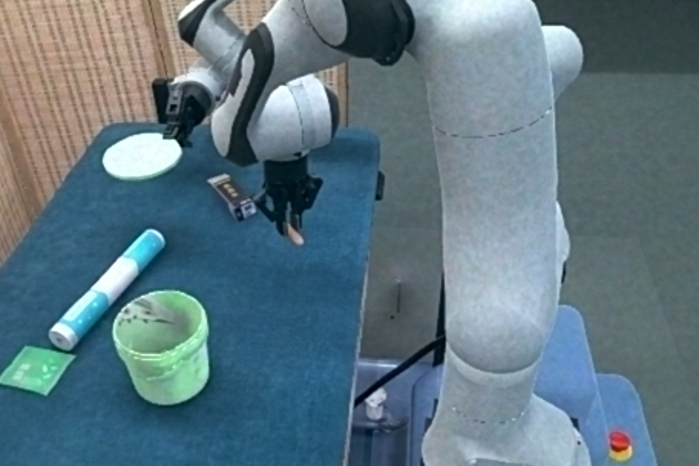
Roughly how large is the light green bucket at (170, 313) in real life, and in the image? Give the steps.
Real size ≈ 17.7 cm
Edges: (160, 291), (160, 404)
Apparent size = 404 - 291 = 113 px
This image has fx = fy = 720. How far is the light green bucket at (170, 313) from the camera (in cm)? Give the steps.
Distance = focal length × real size / apparent size = 720 × 17.7 / 113 = 112.8 cm
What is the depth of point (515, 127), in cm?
61.7
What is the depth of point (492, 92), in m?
0.600
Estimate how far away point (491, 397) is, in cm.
83.1
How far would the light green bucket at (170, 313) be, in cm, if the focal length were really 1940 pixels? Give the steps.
Distance = focal length × real size / apparent size = 1940 × 17.7 / 113 = 303.9 cm
